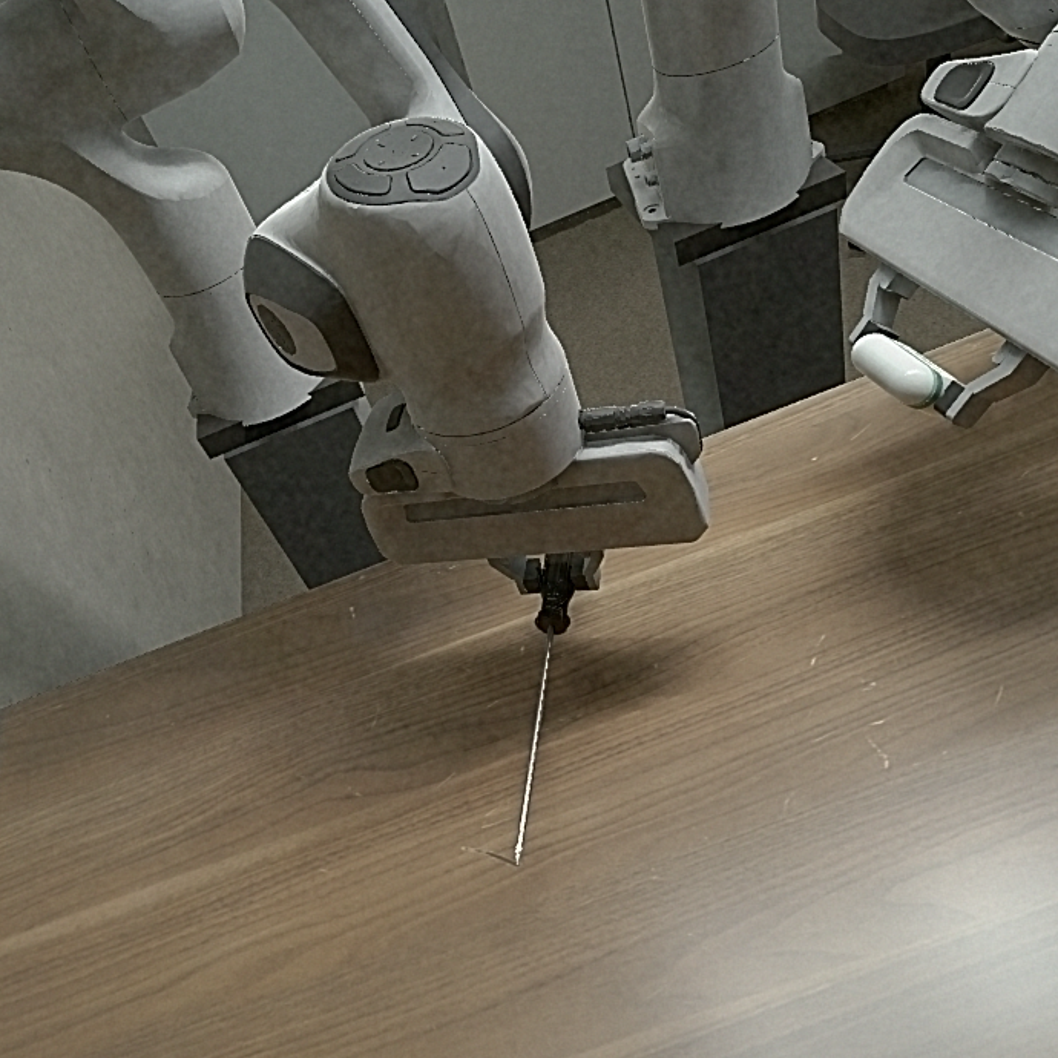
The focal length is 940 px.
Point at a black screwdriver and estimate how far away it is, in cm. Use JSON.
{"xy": [554, 614], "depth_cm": 57.3}
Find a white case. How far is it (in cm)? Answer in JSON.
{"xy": [891, 362], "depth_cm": 49.4}
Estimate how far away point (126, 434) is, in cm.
185.9
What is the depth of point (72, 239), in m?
1.967
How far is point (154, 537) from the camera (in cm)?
180.4
